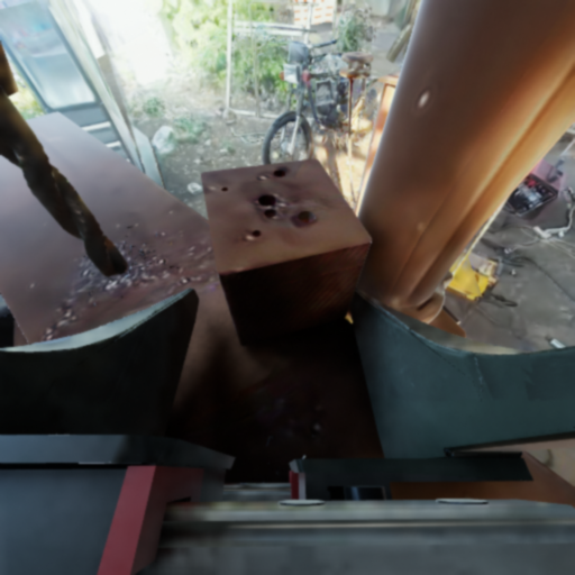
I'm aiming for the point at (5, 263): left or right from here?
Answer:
Confirmed: left.
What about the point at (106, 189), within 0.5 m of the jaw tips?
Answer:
yes
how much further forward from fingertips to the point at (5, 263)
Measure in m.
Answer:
Approx. 0.032 m.
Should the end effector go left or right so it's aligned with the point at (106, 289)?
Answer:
That's left.
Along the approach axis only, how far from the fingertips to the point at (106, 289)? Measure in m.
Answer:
It's 0.012 m.
